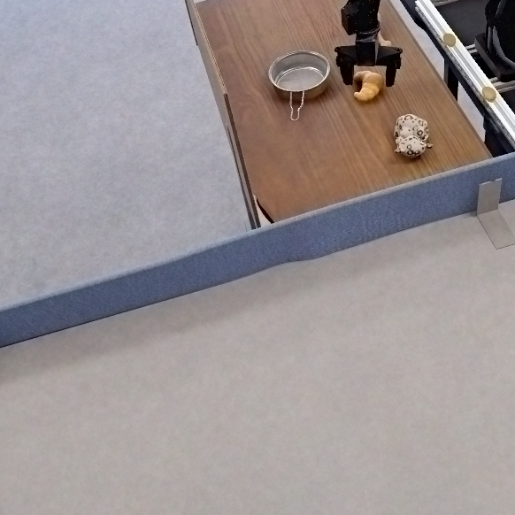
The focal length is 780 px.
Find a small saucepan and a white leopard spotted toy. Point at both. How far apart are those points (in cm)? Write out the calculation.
Small saucepan: at (298, 77), depth: about 130.3 cm
White leopard spotted toy: at (408, 143), depth: about 111.9 cm
Gap across the image: about 18.2 cm
Depth gap = 130.3 - 111.9 = 18.4 cm
Straight-line distance = sqrt(gap across the image^2 + depth gap^2) = sqrt(18.2^2 + 18.4^2) = 25.9 cm
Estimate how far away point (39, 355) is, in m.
1.01
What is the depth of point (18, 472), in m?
0.91
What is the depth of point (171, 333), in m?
1.00
